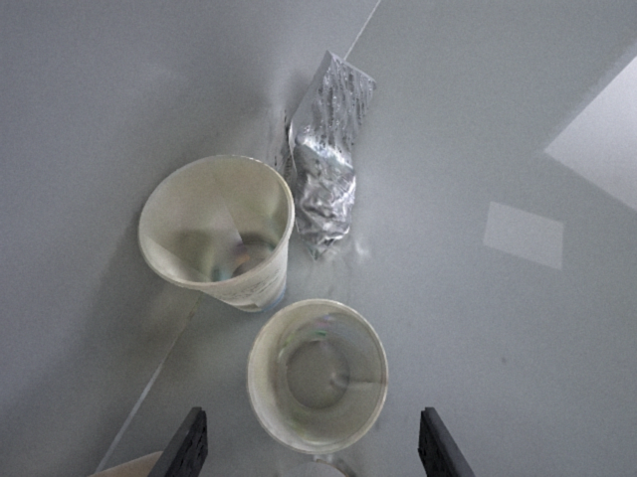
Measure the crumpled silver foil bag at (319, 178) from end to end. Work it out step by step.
Actual span: about 19.5 cm
Opposite edges: (306, 247), (342, 59)
Span in the image = sqrt((342 - 306)^2 + (247 - 59)^2) = 191 px
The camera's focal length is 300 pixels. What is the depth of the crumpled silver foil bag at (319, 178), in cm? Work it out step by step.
Depth = focal length * actual span / span in the image = 300 * 19.5 / 191 = 30.6 cm
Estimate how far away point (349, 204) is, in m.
0.34
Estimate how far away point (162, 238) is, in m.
0.19
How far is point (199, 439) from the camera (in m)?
0.13
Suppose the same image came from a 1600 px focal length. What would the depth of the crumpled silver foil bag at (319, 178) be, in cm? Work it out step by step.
Depth = focal length * actual span / span in the image = 1600 * 19.5 / 191 = 163.4 cm
